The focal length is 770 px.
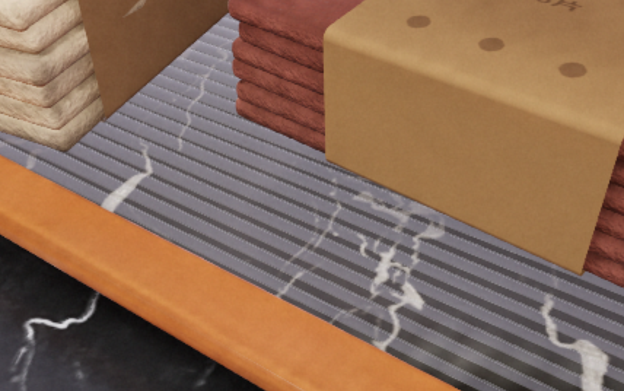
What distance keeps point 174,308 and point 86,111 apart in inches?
3.55

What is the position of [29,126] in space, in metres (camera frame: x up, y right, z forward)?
(0.022, -0.089, 0.237)

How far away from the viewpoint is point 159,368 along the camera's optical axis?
19.6 centimetres

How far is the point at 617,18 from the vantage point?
0.648 ft

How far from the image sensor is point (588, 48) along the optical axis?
188 mm

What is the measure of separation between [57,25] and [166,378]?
0.105 meters

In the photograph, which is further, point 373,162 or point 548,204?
point 373,162

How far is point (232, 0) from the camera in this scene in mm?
222

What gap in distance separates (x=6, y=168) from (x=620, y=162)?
166 millimetres

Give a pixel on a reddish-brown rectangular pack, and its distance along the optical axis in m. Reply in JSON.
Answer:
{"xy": [538, 102], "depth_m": 0.173}

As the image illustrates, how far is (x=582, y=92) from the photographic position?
6.88 inches

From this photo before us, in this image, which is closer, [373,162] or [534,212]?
[534,212]

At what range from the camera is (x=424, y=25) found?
199 mm

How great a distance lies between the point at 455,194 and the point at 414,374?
0.181 ft

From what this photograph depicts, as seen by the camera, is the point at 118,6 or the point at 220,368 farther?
the point at 118,6

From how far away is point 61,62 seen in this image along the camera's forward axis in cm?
22.2

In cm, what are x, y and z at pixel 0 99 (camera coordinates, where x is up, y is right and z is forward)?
(3.0, -9.7, 23.4)

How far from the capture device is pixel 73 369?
0.196 meters
